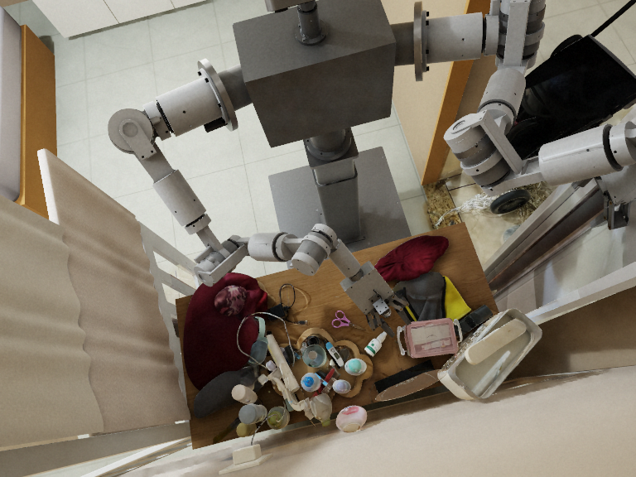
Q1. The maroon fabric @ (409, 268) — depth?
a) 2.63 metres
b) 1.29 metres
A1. b

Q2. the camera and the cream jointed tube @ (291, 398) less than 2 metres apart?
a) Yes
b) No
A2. a

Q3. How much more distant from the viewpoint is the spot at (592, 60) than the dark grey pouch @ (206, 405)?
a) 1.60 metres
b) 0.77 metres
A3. b

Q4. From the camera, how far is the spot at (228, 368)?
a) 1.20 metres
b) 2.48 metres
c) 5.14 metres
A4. a

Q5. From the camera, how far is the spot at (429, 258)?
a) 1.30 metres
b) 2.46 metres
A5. a

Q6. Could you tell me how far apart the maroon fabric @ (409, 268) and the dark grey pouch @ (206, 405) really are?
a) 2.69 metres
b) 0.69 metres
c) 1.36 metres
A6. b

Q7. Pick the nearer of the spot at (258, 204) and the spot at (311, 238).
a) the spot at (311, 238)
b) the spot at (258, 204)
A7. a

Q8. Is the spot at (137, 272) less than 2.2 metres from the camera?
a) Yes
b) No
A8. a

